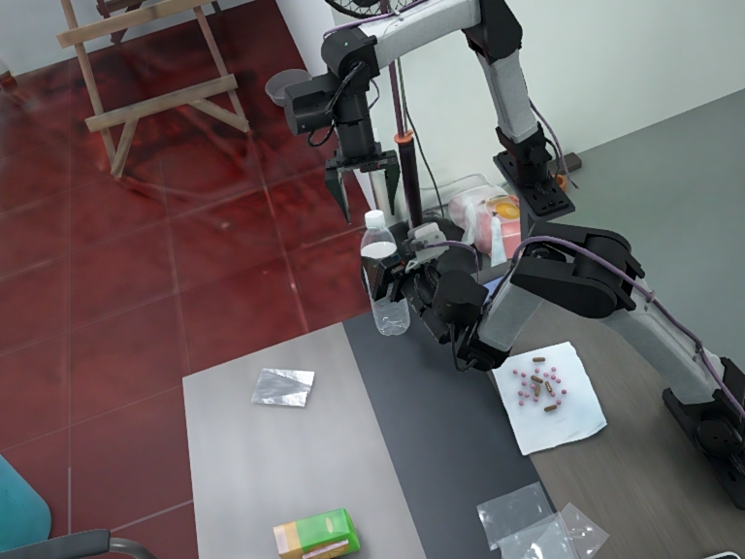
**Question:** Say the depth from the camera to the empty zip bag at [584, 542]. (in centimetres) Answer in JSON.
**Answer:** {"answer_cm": 99.0}

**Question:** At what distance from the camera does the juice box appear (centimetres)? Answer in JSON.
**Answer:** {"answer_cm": 100.0}

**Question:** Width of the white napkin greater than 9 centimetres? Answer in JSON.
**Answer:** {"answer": true}

